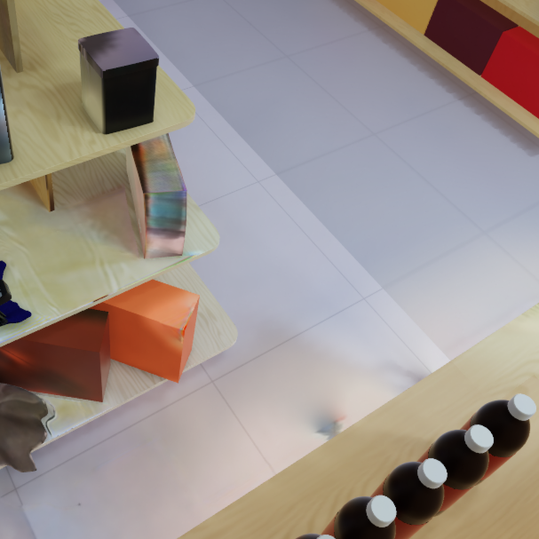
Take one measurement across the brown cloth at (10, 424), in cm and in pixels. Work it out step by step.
Real size ≈ 18.9 cm
Edge pixels: (8, 465), (12, 385)
Apparent size = √((12 − 8)² + (465 − 385)²) = 80 px
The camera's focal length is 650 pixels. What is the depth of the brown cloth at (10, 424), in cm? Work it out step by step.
Distance from the camera = focal length × real size ÷ apparent size = 650 × 18.9 ÷ 80 = 153.6 cm
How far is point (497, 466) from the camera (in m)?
0.959
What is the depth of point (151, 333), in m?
1.641
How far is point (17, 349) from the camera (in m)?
1.564
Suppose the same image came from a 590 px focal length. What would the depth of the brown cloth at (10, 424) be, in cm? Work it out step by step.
Distance from the camera = focal length × real size ÷ apparent size = 590 × 18.9 ÷ 80 = 139.4 cm
